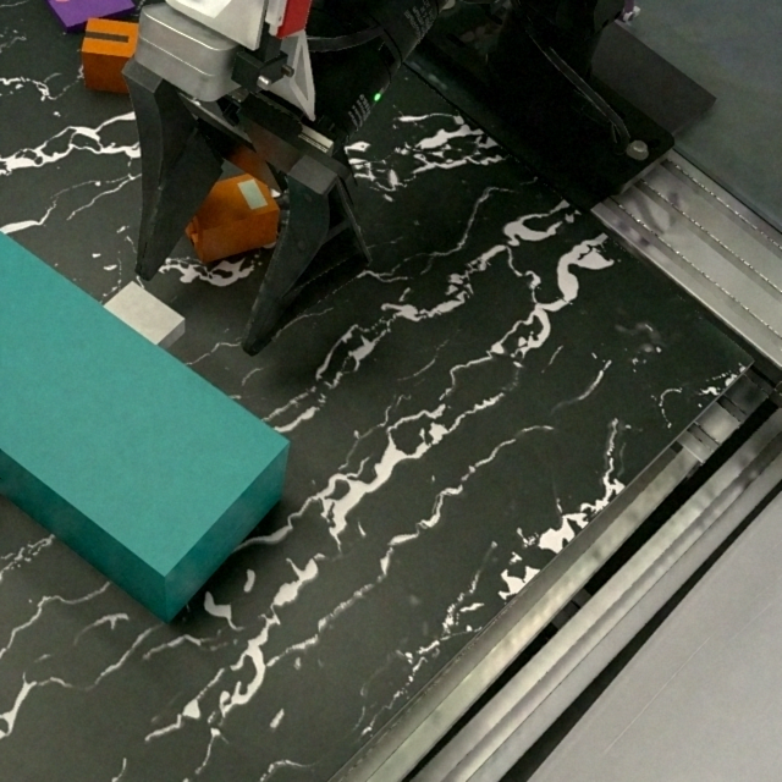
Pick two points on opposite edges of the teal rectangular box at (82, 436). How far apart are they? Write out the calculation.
Real span ~ 11.8 cm
Edges: (24, 511), (179, 315)
Span in the image = sqrt((179 - 24)**2 + (511 - 315)**2) = 250 px
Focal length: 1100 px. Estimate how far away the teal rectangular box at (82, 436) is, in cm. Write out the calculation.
Depth = focal length * real span / span in the image = 1100 * 11.8 / 250 = 51.9 cm
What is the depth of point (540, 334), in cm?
64.1
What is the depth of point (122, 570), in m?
0.498
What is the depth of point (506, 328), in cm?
63.9
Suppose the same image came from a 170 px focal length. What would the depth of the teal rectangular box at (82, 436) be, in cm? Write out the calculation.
Depth = focal length * real span / span in the image = 170 * 11.8 / 250 = 8.0 cm
